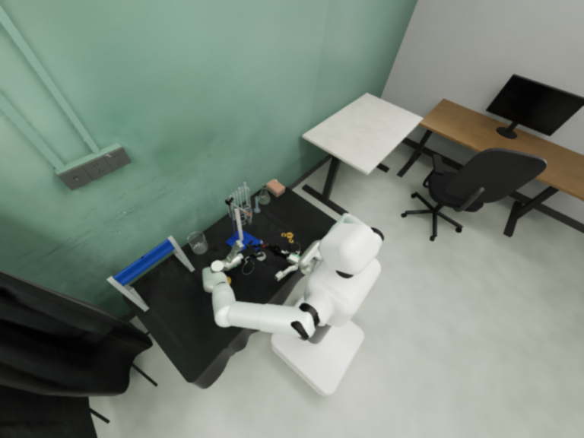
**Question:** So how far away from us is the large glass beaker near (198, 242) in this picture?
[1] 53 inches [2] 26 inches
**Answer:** 1

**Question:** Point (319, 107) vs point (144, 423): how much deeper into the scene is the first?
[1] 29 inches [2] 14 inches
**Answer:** 1

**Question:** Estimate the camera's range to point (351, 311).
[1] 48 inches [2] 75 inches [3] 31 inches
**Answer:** 3

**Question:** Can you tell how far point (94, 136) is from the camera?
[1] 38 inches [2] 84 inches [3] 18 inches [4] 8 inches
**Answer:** 1

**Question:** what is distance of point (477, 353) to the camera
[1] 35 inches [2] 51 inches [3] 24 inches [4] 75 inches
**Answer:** 4

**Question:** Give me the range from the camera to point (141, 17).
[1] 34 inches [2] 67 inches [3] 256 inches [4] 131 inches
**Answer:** 1

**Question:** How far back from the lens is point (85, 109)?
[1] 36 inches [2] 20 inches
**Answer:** 1

